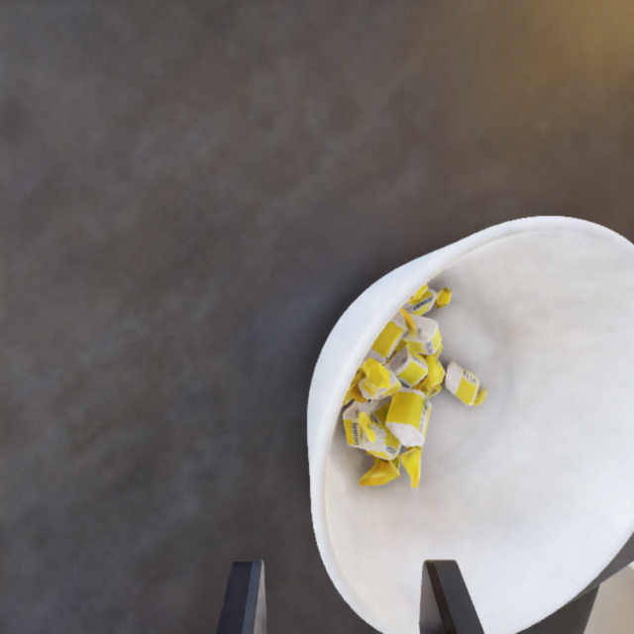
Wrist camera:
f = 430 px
Operator question: how far should I jog the arm left/right and up/down to center on point (x=297, y=335)? Measure in cm. Roughly is fine. Answer: left 1, up 3
Along the gripper's axis, how far is the sweet at pixel (x=381, y=448) ahead of the jaws? Measure in cm. Roughly is fine. Digits only. Answer: 9
to reach point (x=6, y=310) the gripper should move how much each direction in its frame
Measure in cm. Roughly is fine. Answer: left 12, up 5, forward 7
